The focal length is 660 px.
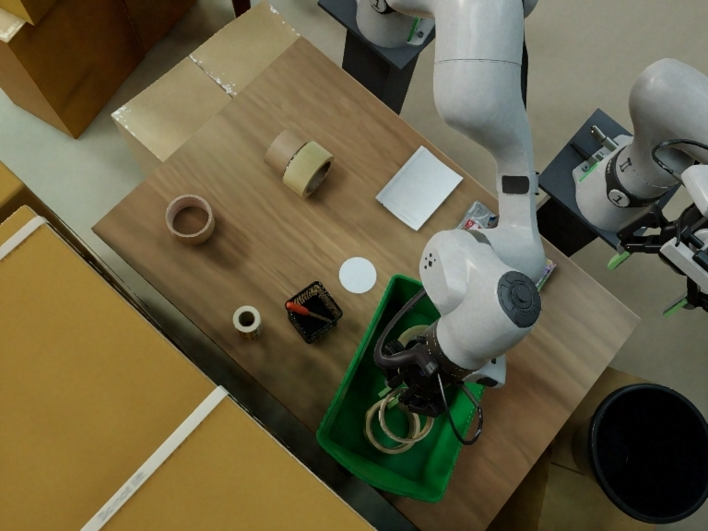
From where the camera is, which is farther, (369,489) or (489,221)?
(369,489)

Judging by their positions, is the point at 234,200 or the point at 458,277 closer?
the point at 458,277

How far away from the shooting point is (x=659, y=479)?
4.587 feet

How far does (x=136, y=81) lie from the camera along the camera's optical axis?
2168 mm

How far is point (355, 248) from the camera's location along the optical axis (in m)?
1.31

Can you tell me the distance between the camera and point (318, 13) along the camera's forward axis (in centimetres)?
230.6

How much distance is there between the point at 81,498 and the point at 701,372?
1992 millimetres

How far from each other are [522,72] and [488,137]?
0.481 feet

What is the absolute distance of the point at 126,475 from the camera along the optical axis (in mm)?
574

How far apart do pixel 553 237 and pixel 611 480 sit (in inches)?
22.42

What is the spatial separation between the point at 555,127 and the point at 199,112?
48.81 inches

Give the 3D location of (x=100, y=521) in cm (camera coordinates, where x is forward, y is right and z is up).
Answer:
(56.0, -21.4, -21.6)

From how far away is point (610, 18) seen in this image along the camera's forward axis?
7.915 feet

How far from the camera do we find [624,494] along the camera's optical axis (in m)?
1.39

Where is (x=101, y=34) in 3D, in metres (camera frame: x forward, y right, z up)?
(1.924, -0.732, 0.671)

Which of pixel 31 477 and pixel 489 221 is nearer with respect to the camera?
pixel 31 477

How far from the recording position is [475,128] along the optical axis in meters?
0.84

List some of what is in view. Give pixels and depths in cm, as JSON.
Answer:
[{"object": "bucket", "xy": [639, 473], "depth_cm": 145.5}, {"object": "black mesh pen holder", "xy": [301, 322], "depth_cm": 125.9}, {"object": "white round disc", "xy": [357, 277], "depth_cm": 129.4}, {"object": "patterned roll", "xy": [248, 312], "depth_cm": 118.1}, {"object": "yellowish tape roll", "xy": [315, 160], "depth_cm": 124.6}]
